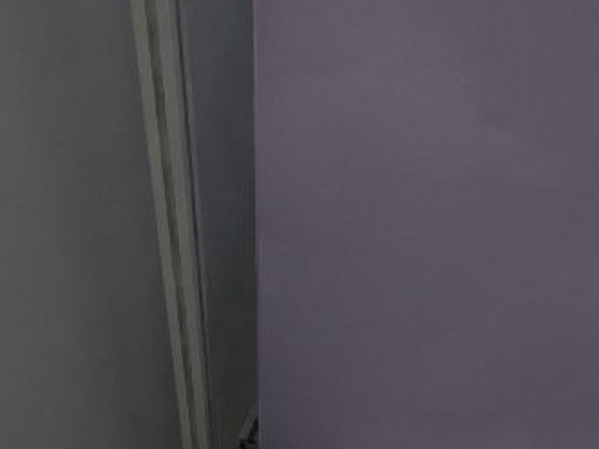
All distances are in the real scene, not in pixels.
How far is the spot at pixel x=172, y=305 located from the spot at pixel x=183, y=419?
roughly 0.159 meters

How far is the spot at pixel x=174, y=283 located from the spot at pixel x=183, y=194?
roughly 0.100 meters

How far is the spot at pixel x=151, y=96 located from the spot at pixel x=180, y=196?
roughly 0.088 meters

